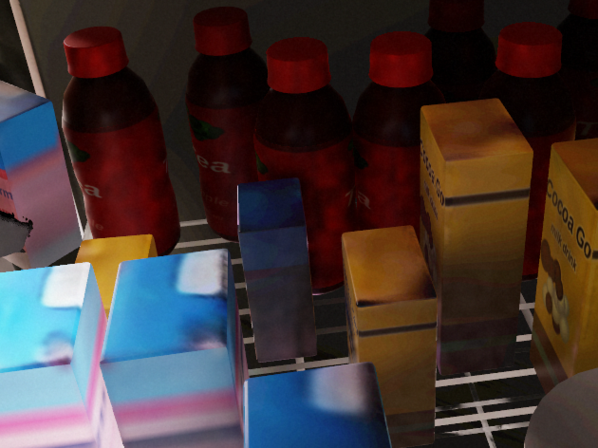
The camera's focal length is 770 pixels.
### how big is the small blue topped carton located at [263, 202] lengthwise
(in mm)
It's about 88 mm long.

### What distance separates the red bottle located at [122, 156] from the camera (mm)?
Looks like 399 mm.

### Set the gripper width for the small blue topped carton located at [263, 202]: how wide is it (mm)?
About 30 mm across.

